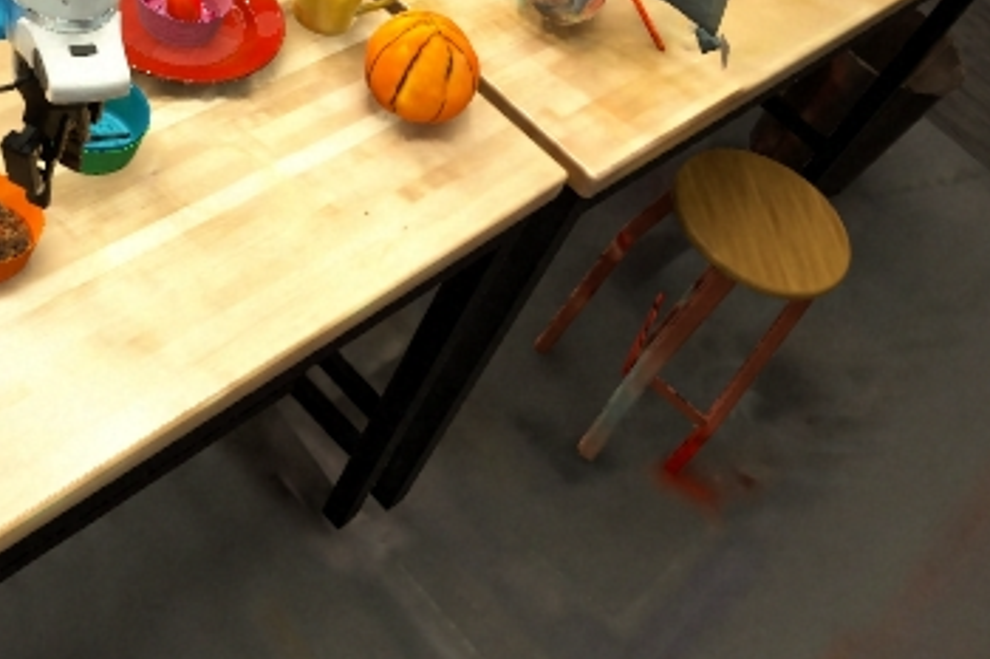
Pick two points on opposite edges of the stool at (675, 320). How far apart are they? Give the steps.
True size ≈ 58.1 cm
Edges: (602, 408), (799, 175)
Size in the image = √((799 - 602)² + (408 - 175)²) = 305 px
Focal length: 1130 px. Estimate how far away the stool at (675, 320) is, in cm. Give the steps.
Depth = focal length × true size / size in the image = 1130 × 58.1 / 305 = 215.3 cm
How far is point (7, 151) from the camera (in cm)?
93.0
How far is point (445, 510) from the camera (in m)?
2.221
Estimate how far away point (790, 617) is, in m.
2.291
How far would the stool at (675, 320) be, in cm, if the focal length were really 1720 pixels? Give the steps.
Depth = focal length × true size / size in the image = 1720 × 58.1 / 305 = 327.6 cm
